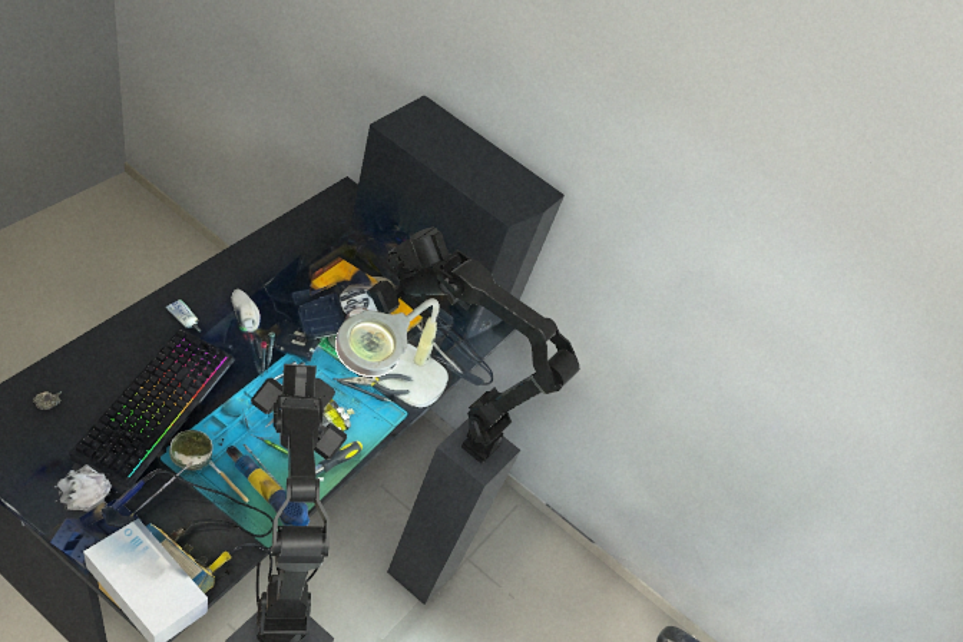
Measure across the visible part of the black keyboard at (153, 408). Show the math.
True size ≈ 13.1 cm
Opposite edges: (127, 388), (177, 428)
Apparent size = √((177 − 127)² + (428 − 388)²) = 64 px
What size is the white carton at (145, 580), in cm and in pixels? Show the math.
True size ≈ 20.1 cm
Opposite edges: (108, 536), (184, 627)
Apparent size = √((184 − 108)² + (627 − 536)²) = 119 px
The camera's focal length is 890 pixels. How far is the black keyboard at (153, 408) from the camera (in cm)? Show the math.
Distance = focal length × true size / apparent size = 890 × 13.1 / 64 = 182.2 cm
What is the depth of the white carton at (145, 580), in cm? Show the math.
Distance = focal length × true size / apparent size = 890 × 20.1 / 119 = 150.3 cm
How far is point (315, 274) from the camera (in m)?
2.14
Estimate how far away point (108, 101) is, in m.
2.87
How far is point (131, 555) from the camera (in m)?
1.49
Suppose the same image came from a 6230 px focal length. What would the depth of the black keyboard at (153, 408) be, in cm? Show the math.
Distance = focal length × true size / apparent size = 6230 × 13.1 / 64 = 1275.2 cm
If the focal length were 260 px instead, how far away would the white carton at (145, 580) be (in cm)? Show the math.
Distance = focal length × true size / apparent size = 260 × 20.1 / 119 = 43.9 cm
